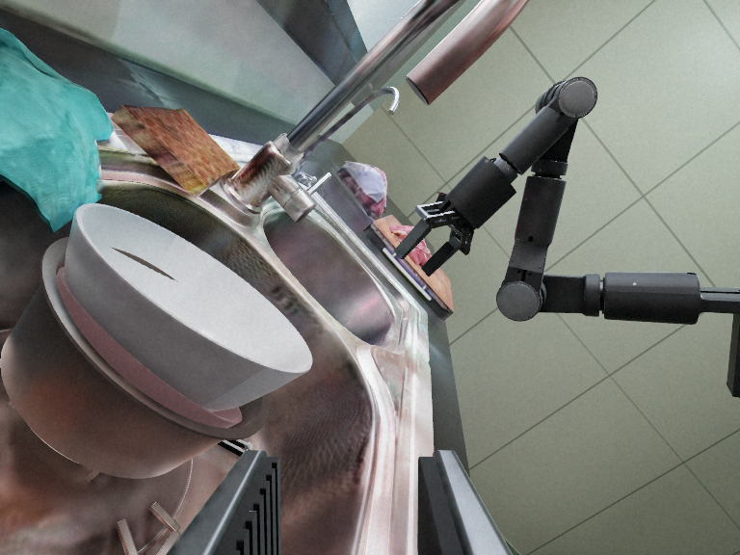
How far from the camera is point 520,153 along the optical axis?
0.594 m

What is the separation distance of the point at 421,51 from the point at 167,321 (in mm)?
1644

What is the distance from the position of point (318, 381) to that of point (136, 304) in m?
0.275

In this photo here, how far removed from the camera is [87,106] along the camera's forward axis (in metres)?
0.312

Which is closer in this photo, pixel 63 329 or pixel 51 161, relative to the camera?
pixel 63 329

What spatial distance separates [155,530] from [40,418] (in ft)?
0.472

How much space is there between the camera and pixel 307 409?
1.534 ft

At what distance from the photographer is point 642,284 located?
0.649 meters

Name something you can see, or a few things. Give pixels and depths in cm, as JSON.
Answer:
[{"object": "large white bowl", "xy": [250, 350], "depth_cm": 38.7}, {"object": "small steel filter tap", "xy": [350, 113], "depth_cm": 55.2}, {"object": "steel faucet spout", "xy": [483, 26], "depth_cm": 24.5}]

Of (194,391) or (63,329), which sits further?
(194,391)

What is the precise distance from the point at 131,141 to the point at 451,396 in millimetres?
494

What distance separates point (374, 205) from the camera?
3.530ft

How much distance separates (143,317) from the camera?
226 mm

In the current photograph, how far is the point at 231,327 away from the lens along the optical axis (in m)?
0.401

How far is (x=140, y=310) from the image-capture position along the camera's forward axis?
22.5 cm

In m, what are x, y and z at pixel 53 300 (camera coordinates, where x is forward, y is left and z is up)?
(0.228, 0.174, -0.012)

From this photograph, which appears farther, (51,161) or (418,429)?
(418,429)

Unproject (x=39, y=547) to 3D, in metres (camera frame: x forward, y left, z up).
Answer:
(0.255, 0.203, -0.166)
